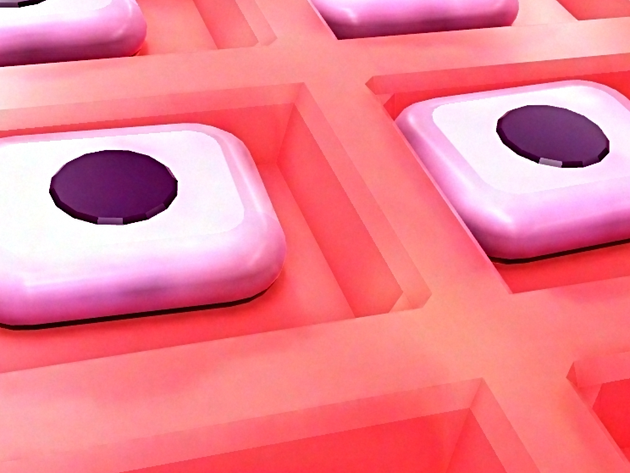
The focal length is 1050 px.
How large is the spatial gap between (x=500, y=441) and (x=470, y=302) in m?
0.022

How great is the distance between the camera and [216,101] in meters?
0.171

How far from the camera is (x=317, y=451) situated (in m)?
0.119

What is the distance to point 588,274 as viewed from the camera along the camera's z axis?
161mm

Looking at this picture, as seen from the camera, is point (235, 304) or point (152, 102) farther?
point (152, 102)

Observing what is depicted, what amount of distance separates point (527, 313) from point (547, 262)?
30mm

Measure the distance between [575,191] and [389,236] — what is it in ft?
0.106

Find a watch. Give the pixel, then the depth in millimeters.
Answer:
[51, 215], 143 millimeters

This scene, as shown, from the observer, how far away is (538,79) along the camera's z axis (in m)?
0.189

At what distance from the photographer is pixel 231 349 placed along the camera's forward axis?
12.5cm

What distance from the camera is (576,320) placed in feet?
0.442

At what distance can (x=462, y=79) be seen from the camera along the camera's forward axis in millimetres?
185

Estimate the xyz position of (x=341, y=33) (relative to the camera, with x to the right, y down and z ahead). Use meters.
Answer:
(0.005, -0.039, 0.204)

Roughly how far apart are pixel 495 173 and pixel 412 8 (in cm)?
5.8

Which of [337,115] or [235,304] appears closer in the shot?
[235,304]

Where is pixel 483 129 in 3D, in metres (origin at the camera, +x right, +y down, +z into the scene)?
(0.027, -0.017, 0.171)

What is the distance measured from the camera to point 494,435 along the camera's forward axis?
0.120 metres

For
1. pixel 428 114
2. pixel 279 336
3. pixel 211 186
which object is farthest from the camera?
pixel 428 114
